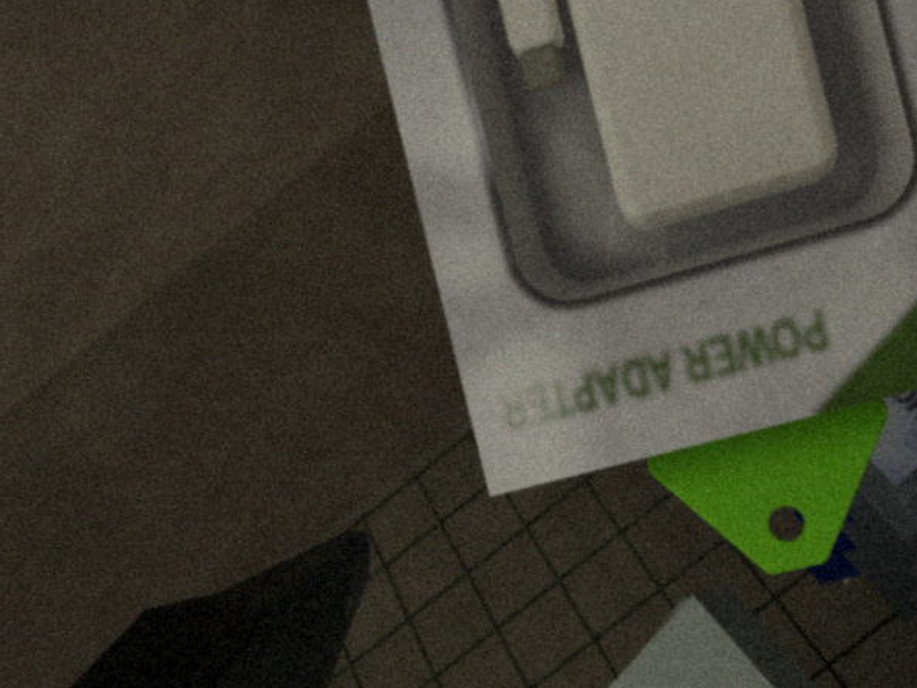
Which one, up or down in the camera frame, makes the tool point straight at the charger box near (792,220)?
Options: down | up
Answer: up
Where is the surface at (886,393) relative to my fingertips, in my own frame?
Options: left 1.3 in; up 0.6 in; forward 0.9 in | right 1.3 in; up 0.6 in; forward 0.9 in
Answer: right 1.3 in; up 0.6 in; forward 0.9 in
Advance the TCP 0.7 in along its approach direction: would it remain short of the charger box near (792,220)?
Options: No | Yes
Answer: Yes
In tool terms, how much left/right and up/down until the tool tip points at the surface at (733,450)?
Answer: Right 0.4 in; up 0.0 in.
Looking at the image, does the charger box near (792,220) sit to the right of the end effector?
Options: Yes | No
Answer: Yes
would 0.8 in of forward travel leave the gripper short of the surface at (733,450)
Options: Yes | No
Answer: Yes
